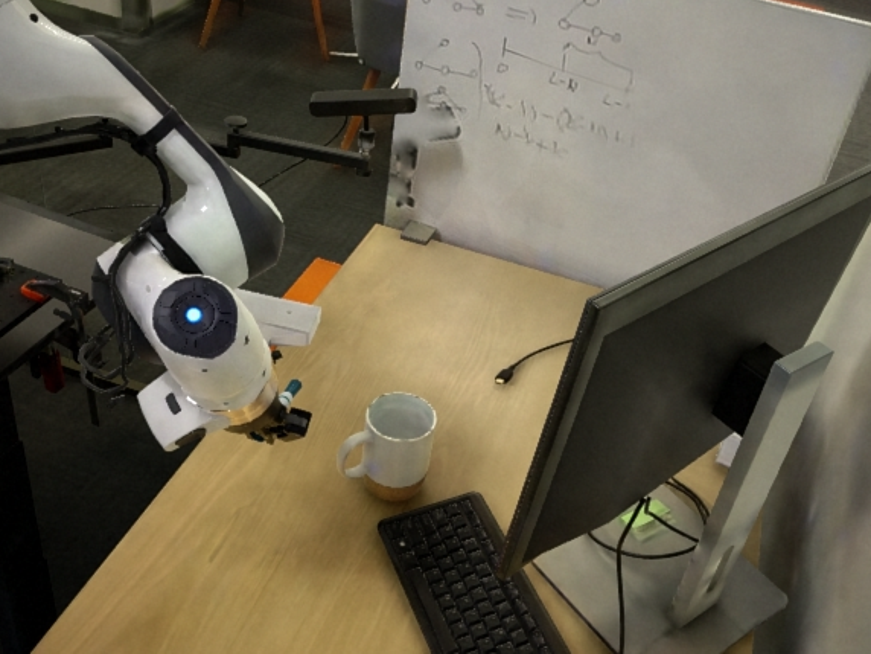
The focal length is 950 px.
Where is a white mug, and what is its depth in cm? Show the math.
Location: (389, 441)
Edges: (367, 489), (420, 397)
Apparent size = √((420 - 367)² + (489 - 397)²) = 106 px
Actual size ≈ 13.5 cm
Distance = focal length · actual size / apparent size = 950 · 13.5 / 106 = 121.0 cm
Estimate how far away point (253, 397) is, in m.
0.879
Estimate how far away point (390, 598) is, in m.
1.090
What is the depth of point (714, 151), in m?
1.521
